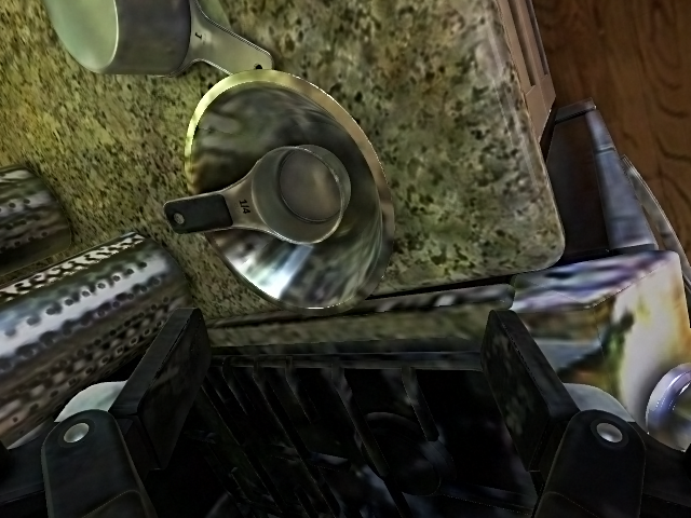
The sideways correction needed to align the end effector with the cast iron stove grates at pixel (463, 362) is 3 in to the right.
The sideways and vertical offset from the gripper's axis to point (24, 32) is 11 in to the left and 4 in up.
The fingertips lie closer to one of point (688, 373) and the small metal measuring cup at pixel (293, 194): the small metal measuring cup at pixel (293, 194).
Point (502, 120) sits 5 in from the gripper's fingertips.
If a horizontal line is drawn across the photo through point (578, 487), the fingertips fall above it.
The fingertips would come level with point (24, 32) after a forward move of 11 in.
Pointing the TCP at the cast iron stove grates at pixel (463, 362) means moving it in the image down.
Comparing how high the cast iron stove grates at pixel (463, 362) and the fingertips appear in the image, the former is lower.
